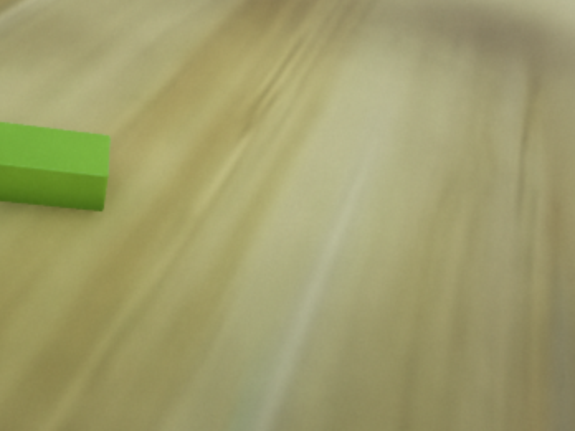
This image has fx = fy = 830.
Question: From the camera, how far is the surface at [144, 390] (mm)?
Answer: 212 millimeters

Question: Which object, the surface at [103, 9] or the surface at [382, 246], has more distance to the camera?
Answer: the surface at [103, 9]

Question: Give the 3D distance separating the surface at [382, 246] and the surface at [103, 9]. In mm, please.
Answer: 183 millimeters

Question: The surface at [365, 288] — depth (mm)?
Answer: 266 millimeters

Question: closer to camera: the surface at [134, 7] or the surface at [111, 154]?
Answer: the surface at [111, 154]

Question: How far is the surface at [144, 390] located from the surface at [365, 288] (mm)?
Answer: 84 millimeters

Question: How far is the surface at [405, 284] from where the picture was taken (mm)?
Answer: 272 millimeters

